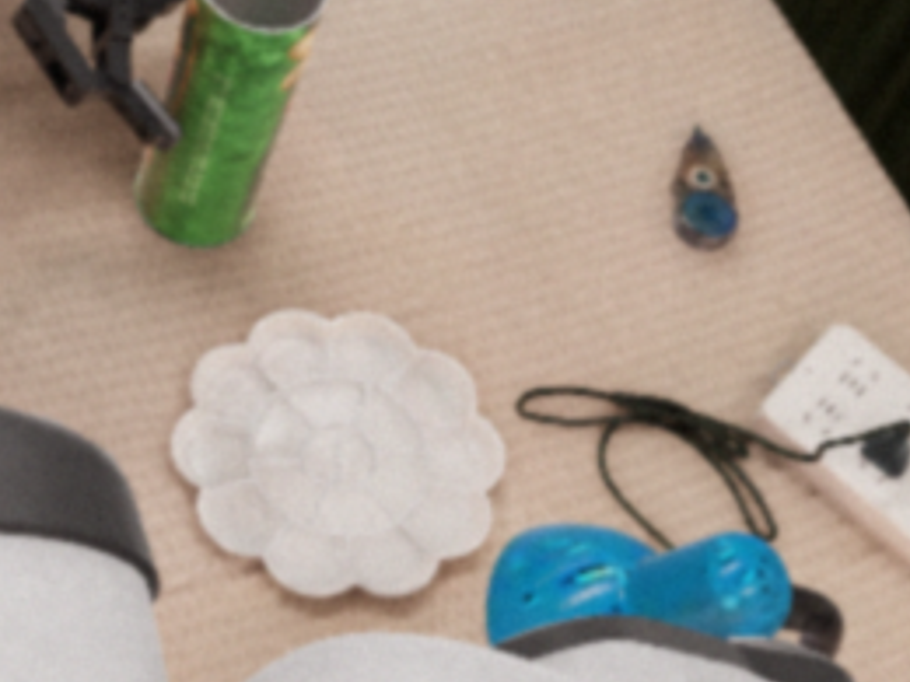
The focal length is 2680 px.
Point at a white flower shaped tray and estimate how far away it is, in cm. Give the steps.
Pixel: (351, 431)
Edges: (196, 364), (480, 542)
Size in pixels = √((480 - 196)² + (542 - 364)²) = 335 px
Real size ≈ 18.2 cm
Distance from the camera = focal length · real size / size in pixels = 2680 · 18.2 / 335 = 145.6 cm
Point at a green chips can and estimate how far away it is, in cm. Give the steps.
Pixel: (187, 183)
Edges: (168, 68), (290, 106)
Size in pixels = √((290 - 168)² + (106 - 68)²) = 128 px
Real size ≈ 6.6 cm
Distance from the camera = focal length · real size / size in pixels = 2680 · 6.6 / 128 = 138.2 cm
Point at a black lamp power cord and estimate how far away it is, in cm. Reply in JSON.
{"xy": [649, 403], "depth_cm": 154.5}
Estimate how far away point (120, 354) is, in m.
1.450
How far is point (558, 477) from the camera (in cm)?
150.4
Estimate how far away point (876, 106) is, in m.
1.946
